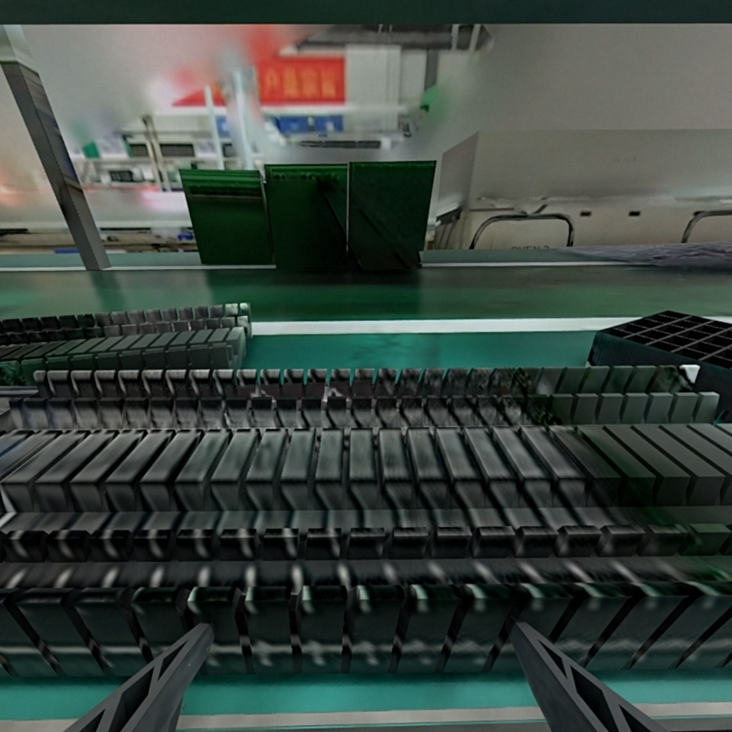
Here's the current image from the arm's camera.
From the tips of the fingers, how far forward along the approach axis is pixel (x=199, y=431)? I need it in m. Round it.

About 0.07 m along the axis.

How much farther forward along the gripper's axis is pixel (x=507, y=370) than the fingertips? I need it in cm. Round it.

About 11 cm, forward only.

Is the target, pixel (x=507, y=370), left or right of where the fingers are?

Should be right.

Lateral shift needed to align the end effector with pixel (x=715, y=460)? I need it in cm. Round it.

16 cm right.

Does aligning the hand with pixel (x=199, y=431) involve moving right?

No

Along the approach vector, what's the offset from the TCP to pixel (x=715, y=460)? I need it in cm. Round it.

5 cm ahead.

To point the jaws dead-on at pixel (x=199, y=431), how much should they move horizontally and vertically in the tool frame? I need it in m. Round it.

You'd move 0.08 m left and 0.03 m up.

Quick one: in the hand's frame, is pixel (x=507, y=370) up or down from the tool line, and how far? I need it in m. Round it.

The gripper should go 0.05 m up.

